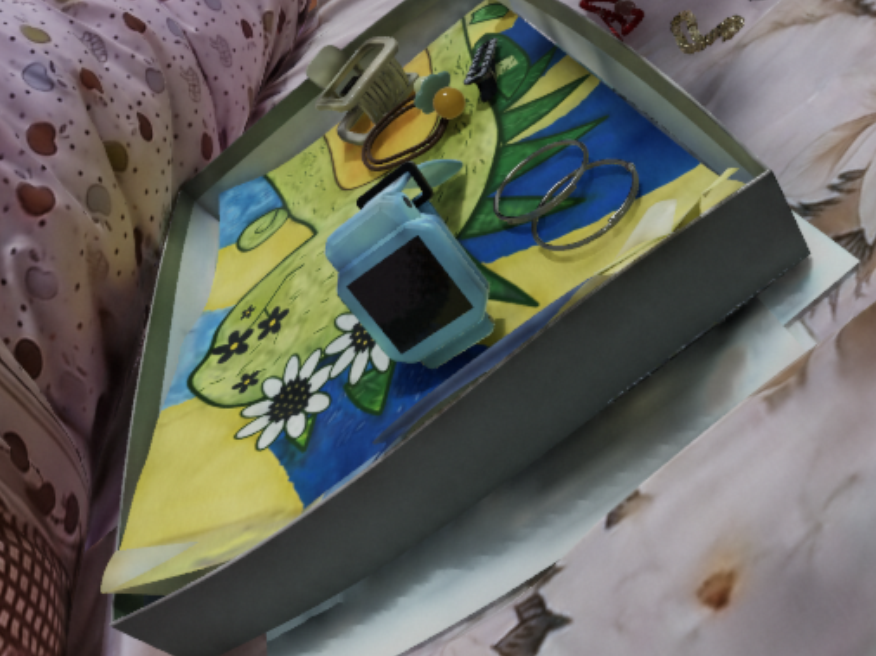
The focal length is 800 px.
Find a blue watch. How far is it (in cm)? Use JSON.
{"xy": [418, 291], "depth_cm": 26.7}
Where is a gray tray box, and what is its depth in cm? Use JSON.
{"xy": [357, 532], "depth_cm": 23.4}
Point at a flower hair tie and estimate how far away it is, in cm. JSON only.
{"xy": [445, 106], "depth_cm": 39.0}
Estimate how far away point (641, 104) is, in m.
0.314
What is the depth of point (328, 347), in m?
0.342
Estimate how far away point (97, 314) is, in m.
0.391
